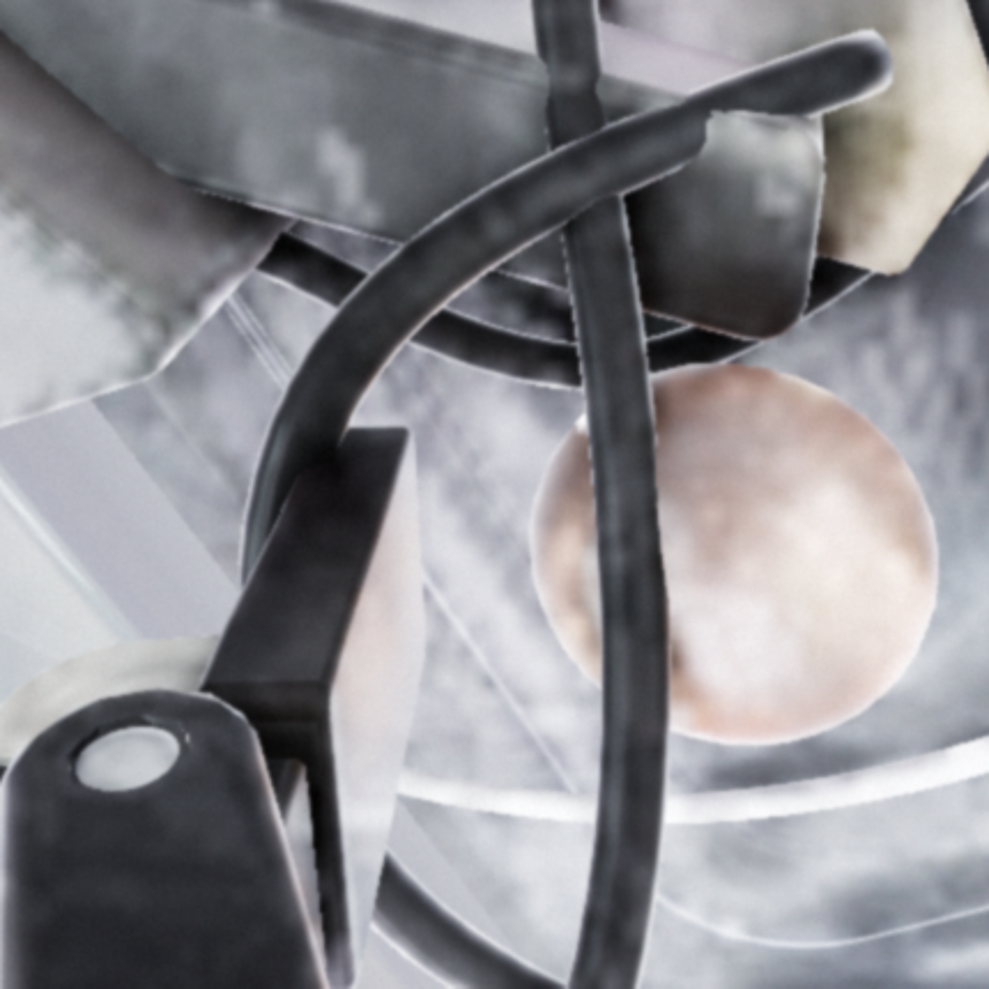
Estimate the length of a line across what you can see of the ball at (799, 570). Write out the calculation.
Physical span: about 2.9 cm
Edge pixels: (788, 375), (809, 735)
Apparent span = sqrt((809 - 788)^2 + (735 - 375)^2) = 361 px
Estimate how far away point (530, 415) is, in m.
0.147
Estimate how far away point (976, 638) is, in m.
0.153
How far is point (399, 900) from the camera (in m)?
0.112
